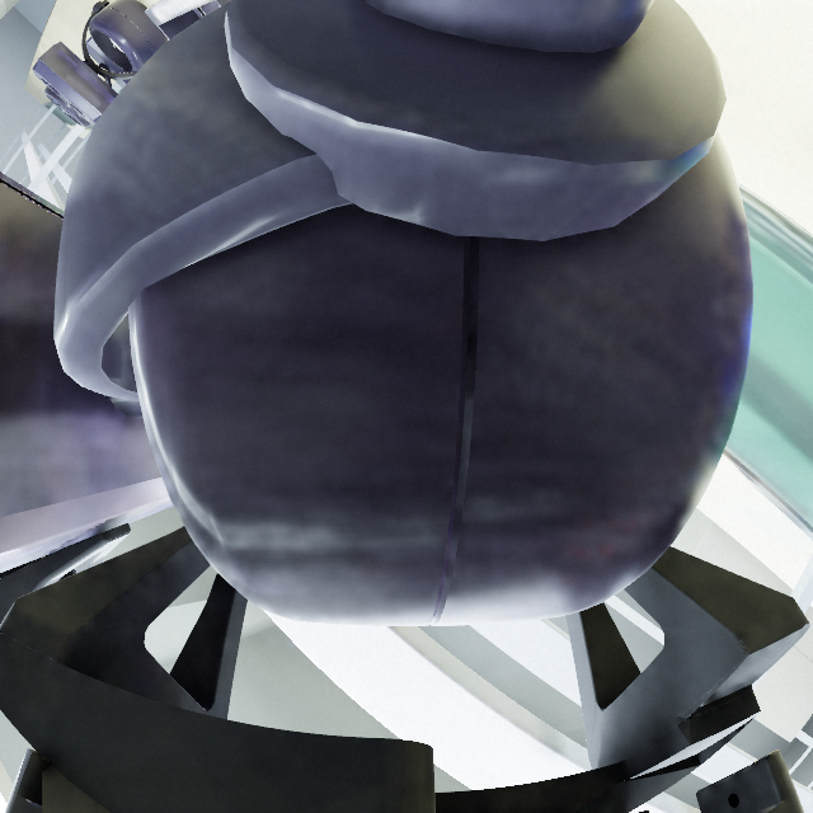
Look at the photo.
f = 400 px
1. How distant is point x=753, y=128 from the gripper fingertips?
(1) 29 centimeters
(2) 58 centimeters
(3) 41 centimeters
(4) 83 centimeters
(1)
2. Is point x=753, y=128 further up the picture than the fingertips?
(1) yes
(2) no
(1)
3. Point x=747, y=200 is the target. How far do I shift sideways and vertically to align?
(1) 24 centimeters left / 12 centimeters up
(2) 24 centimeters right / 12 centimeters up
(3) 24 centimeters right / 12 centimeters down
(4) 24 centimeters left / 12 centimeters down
(2)
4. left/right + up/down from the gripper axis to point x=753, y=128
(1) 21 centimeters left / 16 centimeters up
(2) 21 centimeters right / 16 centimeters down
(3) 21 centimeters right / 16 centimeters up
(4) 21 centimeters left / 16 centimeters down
(3)
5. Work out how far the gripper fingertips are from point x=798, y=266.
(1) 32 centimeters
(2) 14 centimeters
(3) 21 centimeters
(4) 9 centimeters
(1)
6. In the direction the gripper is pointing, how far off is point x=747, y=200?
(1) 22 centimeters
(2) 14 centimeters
(2)
